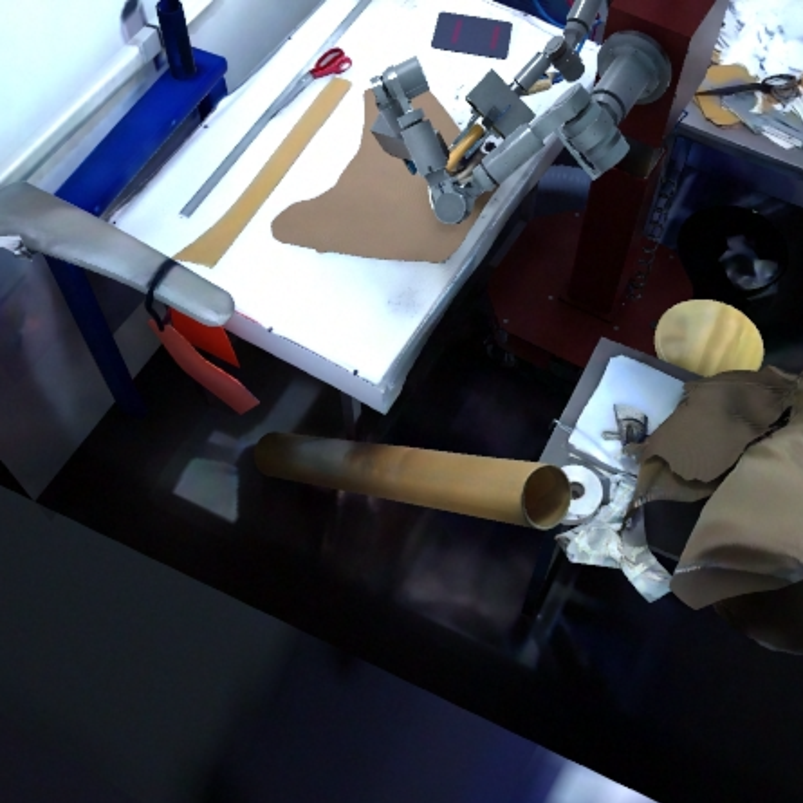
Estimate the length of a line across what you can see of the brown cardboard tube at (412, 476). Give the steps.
Physical span ~ 13.0 cm
Edge pixels: (409, 503), (416, 447)
Span in the image = sqrt((416 - 409)**2 + (503 - 447)**2) = 56 px
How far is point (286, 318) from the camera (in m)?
2.205
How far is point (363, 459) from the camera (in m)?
2.377
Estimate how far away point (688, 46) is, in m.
1.913
